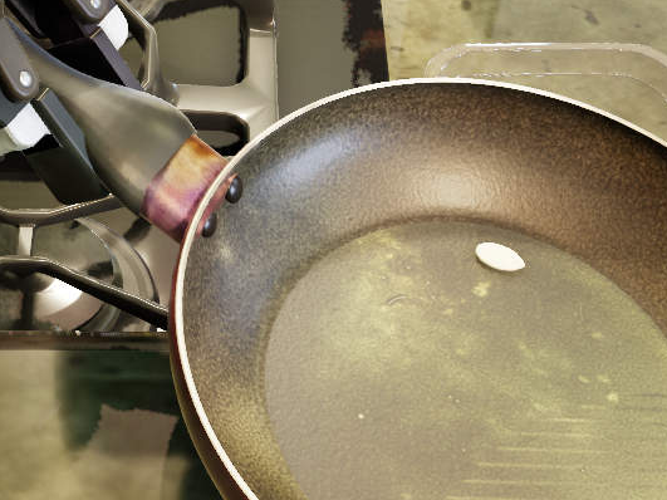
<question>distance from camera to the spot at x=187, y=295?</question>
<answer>440 millimetres.</answer>
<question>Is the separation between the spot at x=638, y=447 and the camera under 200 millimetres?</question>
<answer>Nope.</answer>
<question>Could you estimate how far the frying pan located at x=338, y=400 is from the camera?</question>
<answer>452 millimetres.</answer>
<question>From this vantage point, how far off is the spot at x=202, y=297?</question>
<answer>447 millimetres.</answer>
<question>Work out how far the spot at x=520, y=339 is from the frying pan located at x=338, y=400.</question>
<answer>66 millimetres.</answer>
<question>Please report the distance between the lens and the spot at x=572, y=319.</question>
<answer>490 millimetres.</answer>
